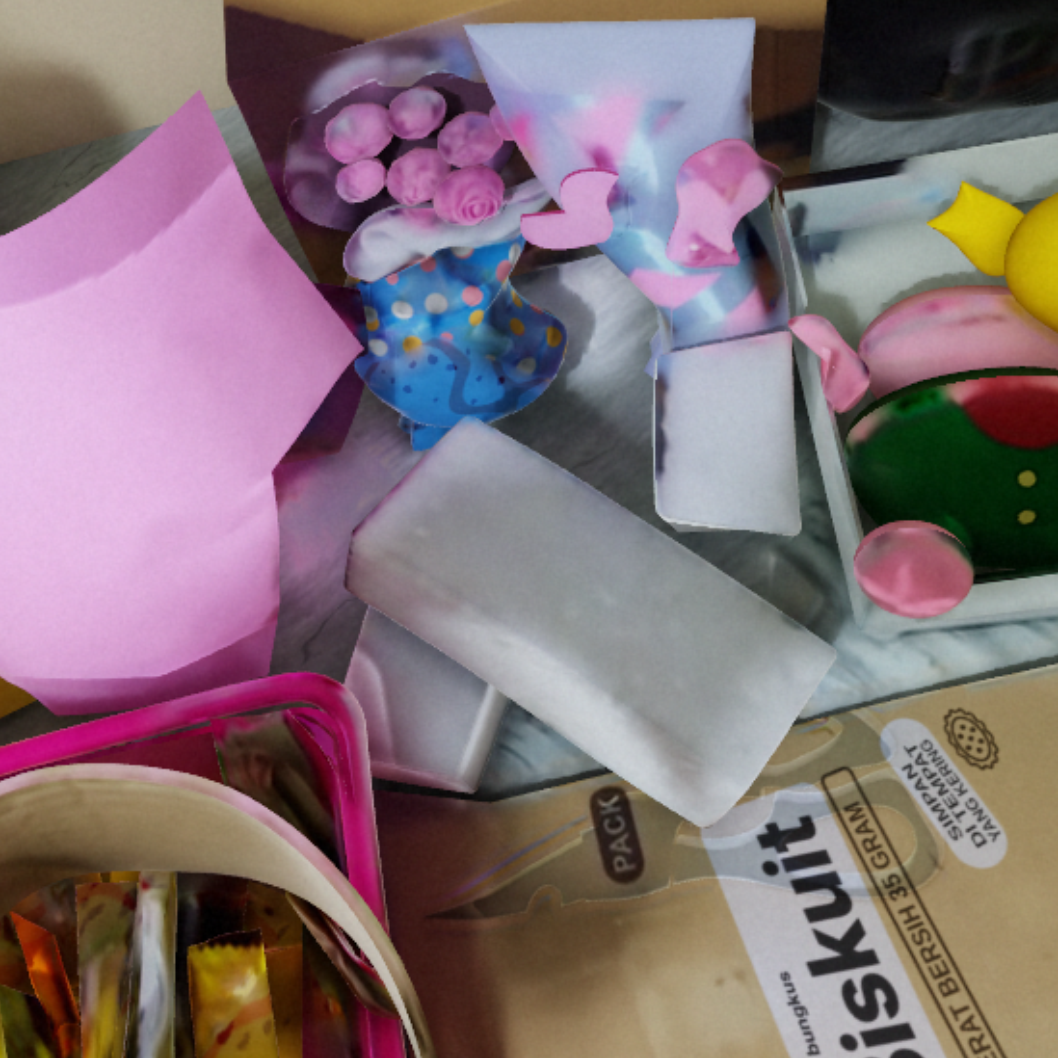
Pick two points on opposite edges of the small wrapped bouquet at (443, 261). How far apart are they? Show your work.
Physical size ≈ 15.5 cm
Endpoints: (373, 81), (505, 416)
Size in pixels = √((505 − 373)² + (416 − 81)²) = 360 px
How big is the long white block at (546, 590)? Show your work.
Physical size ≈ 16.8 cm
Endpoints: (391, 487), (778, 745)
Size in pixels = √((778 − 391)² + (745 − 487)²) = 465 px
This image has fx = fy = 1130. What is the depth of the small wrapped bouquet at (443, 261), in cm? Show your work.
Distance = focal length × physical size / size in pixels = 1130 × 15.5 / 360 = 48.7 cm
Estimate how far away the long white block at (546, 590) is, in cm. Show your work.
Distance = focal length × physical size / size in pixels = 1130 × 16.8 / 465 = 40.8 cm
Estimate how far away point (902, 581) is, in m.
0.388
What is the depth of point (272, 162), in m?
0.482
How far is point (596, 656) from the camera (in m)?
0.407
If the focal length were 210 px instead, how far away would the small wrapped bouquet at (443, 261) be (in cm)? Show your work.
Distance = focal length × physical size / size in pixels = 210 × 15.5 / 360 = 9.0 cm
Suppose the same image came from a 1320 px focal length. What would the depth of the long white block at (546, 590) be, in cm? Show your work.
Distance = focal length × physical size / size in pixels = 1320 × 16.8 / 465 = 47.7 cm
